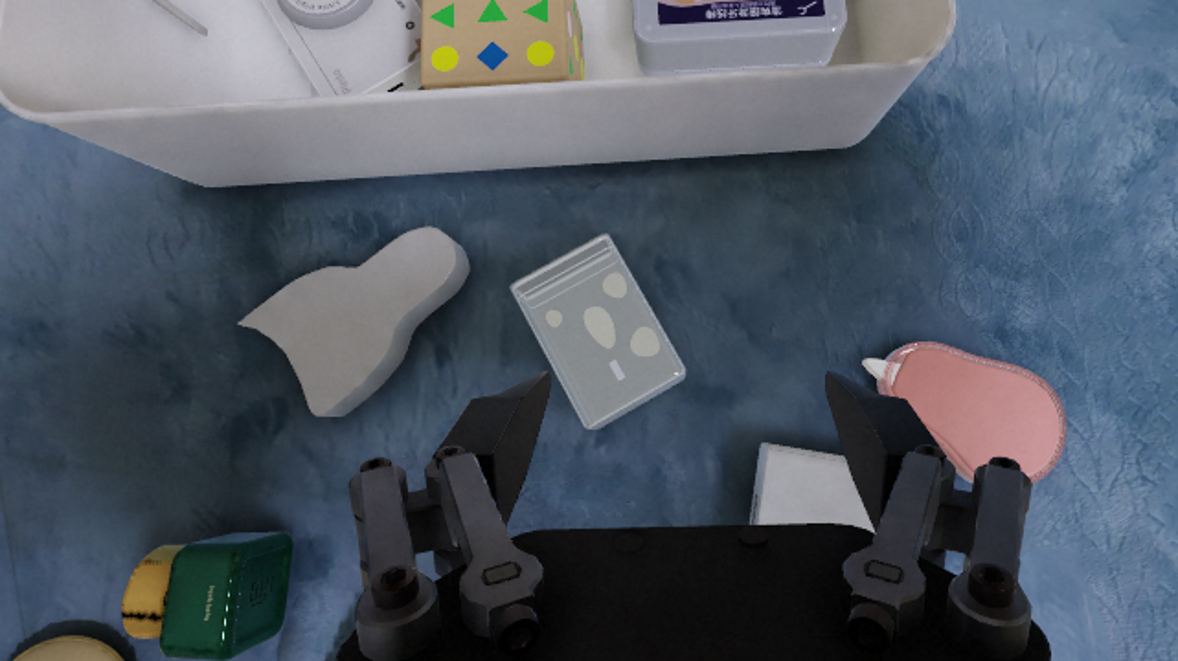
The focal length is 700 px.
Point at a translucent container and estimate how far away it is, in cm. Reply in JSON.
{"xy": [605, 347], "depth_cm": 27.0}
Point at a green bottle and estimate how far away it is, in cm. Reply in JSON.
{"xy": [241, 575], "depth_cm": 24.7}
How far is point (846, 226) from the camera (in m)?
0.311
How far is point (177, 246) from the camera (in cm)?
30.9
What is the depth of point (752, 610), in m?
0.097
